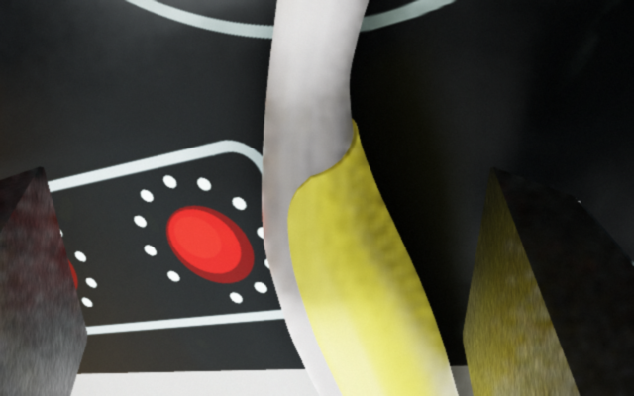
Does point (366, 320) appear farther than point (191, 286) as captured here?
No

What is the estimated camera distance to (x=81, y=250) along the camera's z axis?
0.433ft

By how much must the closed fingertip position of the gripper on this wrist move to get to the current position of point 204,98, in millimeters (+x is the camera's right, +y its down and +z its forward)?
(-10, -20, 20)

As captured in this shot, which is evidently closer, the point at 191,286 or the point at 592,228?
the point at 592,228

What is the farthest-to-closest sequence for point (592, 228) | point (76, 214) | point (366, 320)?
point (76, 214), point (366, 320), point (592, 228)

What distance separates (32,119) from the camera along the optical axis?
117mm

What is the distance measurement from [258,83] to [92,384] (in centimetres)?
8.9

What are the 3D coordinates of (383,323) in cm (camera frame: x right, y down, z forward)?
(0.8, 1.5, 8.9)

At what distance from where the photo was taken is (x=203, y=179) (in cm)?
11.2

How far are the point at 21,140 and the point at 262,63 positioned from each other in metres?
0.048

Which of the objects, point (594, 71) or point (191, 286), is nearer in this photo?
point (594, 71)

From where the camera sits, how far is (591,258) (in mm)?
62

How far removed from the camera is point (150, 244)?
0.124m

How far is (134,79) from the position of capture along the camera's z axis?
10.6 centimetres

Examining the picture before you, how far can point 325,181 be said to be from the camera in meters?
0.078

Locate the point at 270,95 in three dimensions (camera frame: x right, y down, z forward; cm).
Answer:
(-0.5, -1.0, 7.5)

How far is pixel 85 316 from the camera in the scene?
14.3 centimetres

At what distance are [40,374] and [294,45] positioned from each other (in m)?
0.041

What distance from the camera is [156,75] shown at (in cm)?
10.4

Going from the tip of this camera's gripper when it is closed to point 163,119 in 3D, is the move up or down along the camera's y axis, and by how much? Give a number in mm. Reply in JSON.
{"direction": "up", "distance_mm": 18}

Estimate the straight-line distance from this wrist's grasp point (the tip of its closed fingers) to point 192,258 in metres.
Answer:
0.043

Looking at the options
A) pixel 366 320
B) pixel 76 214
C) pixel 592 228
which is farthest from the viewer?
pixel 76 214

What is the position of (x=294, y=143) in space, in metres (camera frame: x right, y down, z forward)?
(-0.002, -0.006, 0.076)

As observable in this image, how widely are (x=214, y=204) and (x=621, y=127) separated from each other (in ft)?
0.193

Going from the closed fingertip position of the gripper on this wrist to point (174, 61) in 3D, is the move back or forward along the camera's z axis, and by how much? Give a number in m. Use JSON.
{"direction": "forward", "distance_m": 0.018}
